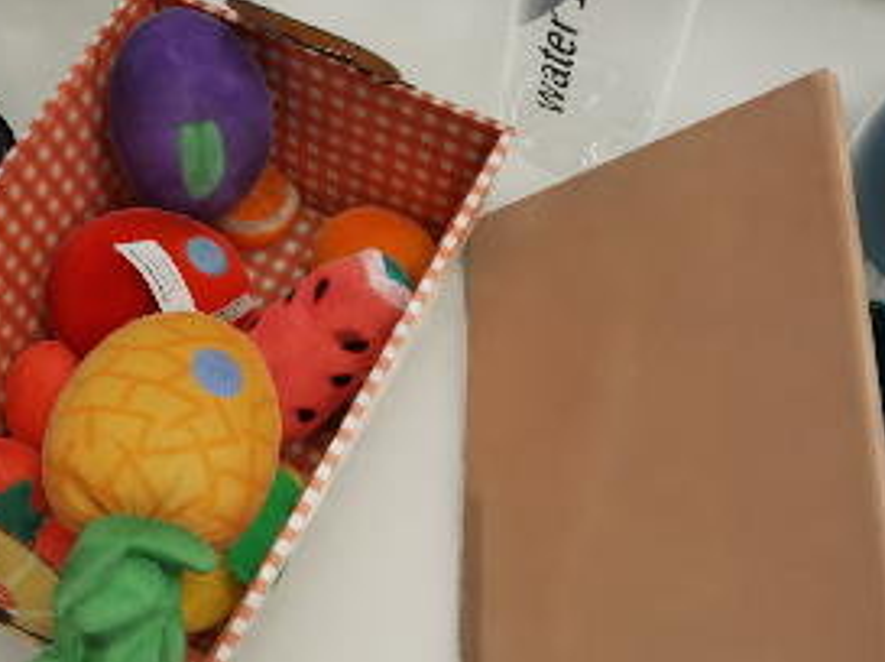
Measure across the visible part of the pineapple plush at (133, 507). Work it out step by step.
Physical size ≈ 7.1 cm
Endpoints: (42, 471), (229, 545)
Size in pixels = √((229 − 42)² + (545 − 471)²) = 201 px
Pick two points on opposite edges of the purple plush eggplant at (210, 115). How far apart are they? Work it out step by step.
Physical size ≈ 6.7 cm
Endpoints: (110, 115), (271, 115)
Size in pixels = 271 − 110 = 161 px
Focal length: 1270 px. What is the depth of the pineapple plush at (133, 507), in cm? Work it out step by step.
Depth = focal length × physical size / size in pixels = 1270 × 7.1 / 201 = 44.9 cm
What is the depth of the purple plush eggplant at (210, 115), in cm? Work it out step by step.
Depth = focal length × physical size / size in pixels = 1270 × 6.7 / 161 = 52.9 cm
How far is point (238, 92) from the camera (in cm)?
51.8
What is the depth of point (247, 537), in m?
0.499
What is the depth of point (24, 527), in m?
0.510
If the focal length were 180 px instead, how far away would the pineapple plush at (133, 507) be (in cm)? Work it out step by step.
Depth = focal length × physical size / size in pixels = 180 × 7.1 / 201 = 6.4 cm
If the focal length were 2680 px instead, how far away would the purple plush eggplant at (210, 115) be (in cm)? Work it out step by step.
Depth = focal length × physical size / size in pixels = 2680 × 6.7 / 161 = 111.5 cm
